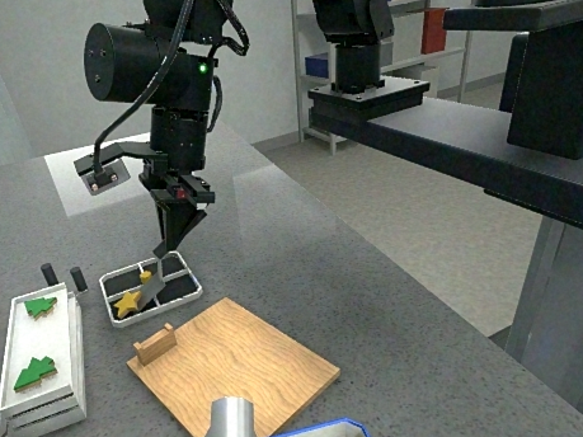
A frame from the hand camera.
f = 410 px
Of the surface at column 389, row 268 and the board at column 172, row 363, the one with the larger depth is the surface at column 389, row 268.
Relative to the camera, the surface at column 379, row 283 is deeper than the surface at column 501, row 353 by 9.6cm.
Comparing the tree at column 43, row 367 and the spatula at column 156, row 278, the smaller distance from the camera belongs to the tree.
